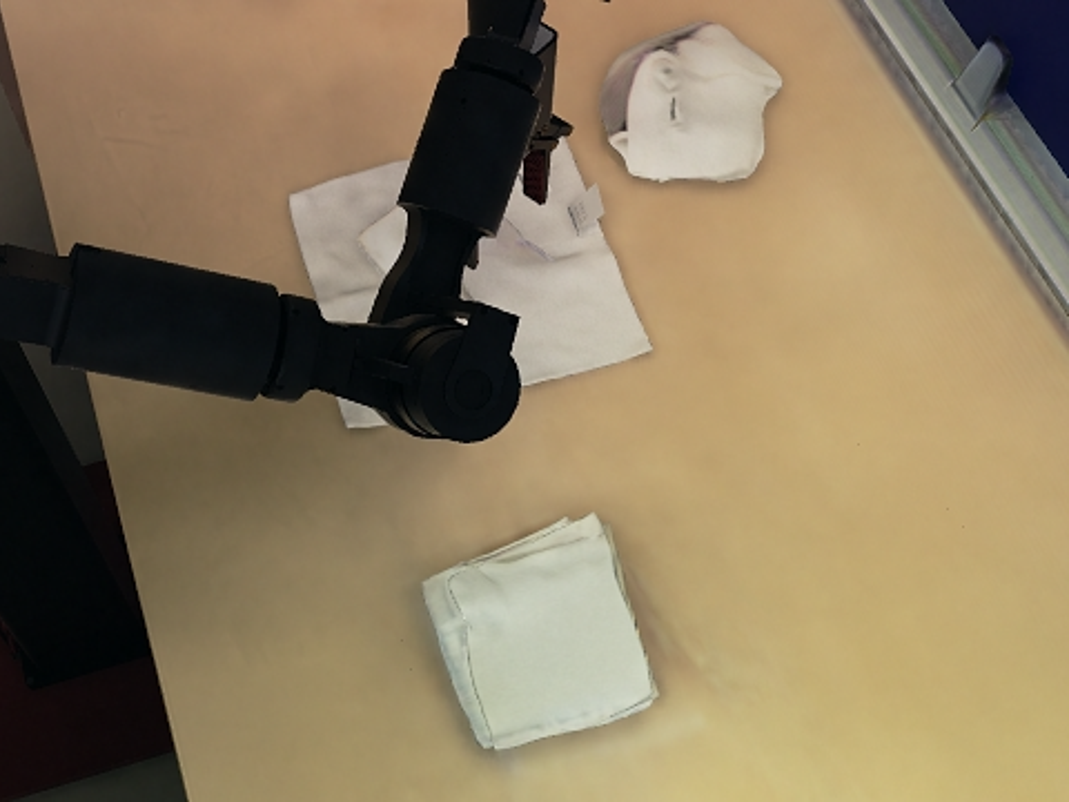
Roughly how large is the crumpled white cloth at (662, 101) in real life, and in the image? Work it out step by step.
Physical size ≈ 17.5 cm
Opposite edges: (599, 101), (768, 101)
Size in the image = 768 − 599 = 169 px
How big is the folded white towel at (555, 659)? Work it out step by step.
Physical size ≈ 16.7 cm
Opposite edges: (519, 548), (578, 730)
Size in the image = √((578 − 519)² + (730 − 548)²) = 191 px
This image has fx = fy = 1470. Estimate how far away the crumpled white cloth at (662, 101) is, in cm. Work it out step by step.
Distance = focal length × physical size / size in the image = 1470 × 17.5 / 169 = 152.2 cm
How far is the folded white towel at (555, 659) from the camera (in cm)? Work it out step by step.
Distance = focal length × physical size / size in the image = 1470 × 16.7 / 191 = 128.5 cm
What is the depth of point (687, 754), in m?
1.216
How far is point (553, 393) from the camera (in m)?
1.404
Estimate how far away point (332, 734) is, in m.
1.249
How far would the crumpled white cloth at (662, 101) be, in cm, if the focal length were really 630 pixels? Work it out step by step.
Distance = focal length × physical size / size in the image = 630 × 17.5 / 169 = 65.2 cm
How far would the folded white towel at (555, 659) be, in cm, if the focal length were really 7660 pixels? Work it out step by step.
Distance = focal length × physical size / size in the image = 7660 × 16.7 / 191 = 669.7 cm
